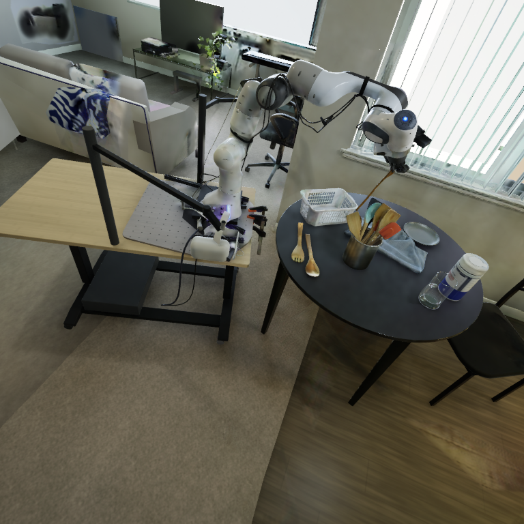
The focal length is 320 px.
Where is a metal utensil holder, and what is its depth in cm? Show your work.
Pixel: (358, 258)
Edge pixels: (347, 244), (373, 255)
Span in the image = √((373 - 347)² + (255 - 244)²) = 28 px
Physical span ≈ 12.9 cm
Distance from the camera = focal length · physical span / span in the image = 320 · 12.9 / 28 = 147.4 cm
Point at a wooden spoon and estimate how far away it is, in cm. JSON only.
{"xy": [311, 265], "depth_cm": 147.6}
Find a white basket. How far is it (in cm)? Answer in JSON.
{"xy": [319, 216], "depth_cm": 165.9}
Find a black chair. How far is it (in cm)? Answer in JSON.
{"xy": [495, 333], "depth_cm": 179.8}
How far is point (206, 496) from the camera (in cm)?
143.0
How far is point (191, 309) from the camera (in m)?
2.123
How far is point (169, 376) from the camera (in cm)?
178.6
